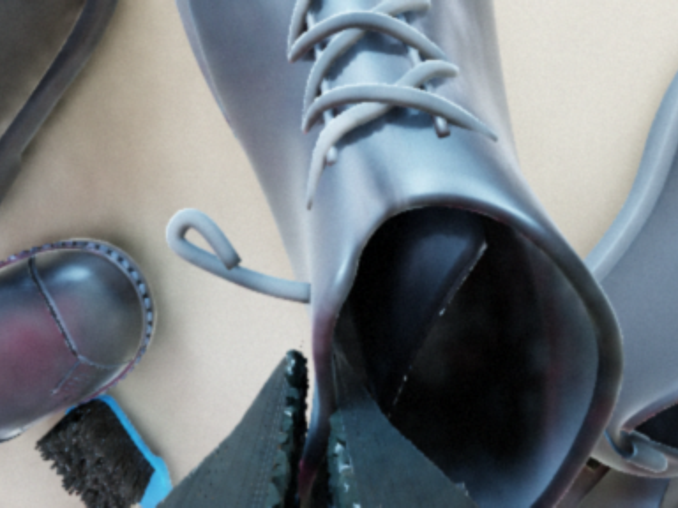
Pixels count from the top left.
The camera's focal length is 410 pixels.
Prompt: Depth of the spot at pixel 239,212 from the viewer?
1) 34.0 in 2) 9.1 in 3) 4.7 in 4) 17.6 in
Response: 2) 9.1 in

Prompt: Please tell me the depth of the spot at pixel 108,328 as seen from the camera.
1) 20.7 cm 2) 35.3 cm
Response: 1) 20.7 cm

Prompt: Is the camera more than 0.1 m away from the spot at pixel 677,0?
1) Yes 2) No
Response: 1) Yes

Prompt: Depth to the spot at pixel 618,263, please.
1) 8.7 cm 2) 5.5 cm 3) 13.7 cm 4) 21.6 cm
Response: 4) 21.6 cm

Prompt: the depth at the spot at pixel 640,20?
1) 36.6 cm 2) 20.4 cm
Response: 2) 20.4 cm

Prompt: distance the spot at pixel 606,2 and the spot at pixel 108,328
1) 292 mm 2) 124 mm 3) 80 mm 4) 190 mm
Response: 1) 292 mm

